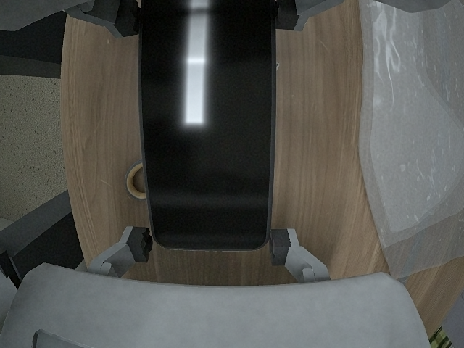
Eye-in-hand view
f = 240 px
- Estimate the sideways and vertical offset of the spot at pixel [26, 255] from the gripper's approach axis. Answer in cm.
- To center the spot at pixel [26, 255] on the tool axis, the gripper moves 38.7 centimetres left and 19.1 centimetres down.
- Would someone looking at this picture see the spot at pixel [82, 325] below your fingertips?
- Yes.
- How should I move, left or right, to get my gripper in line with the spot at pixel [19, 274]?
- Relative to my fingers, the spot at pixel [19, 274] is on my left.
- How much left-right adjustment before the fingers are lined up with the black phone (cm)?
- The left/right displacement of the black phone relative to the tool tip is 0.5 centimetres left.
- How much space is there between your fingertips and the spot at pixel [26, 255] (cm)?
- Distance from the claw tips to the spot at pixel [26, 255] is estimated at 43.9 centimetres.
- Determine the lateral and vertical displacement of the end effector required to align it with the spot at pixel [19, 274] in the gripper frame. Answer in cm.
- The alignment correction needed for the spot at pixel [19, 274] in gripper coordinates is 38.7 centimetres left and 20.1 centimetres down.
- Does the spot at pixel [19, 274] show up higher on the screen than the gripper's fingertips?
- No.
